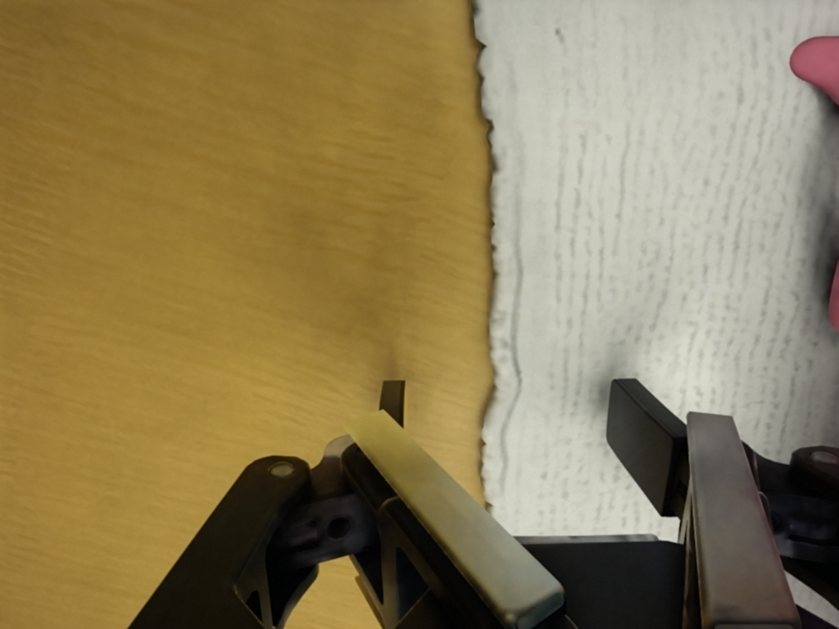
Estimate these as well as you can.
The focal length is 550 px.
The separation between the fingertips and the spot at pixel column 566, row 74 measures ten centimetres.
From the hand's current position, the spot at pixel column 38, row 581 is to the left.
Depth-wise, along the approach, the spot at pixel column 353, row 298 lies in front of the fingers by one centimetre.
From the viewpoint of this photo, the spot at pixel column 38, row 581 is twenty centimetres away.
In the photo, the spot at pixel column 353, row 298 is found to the left of the gripper.
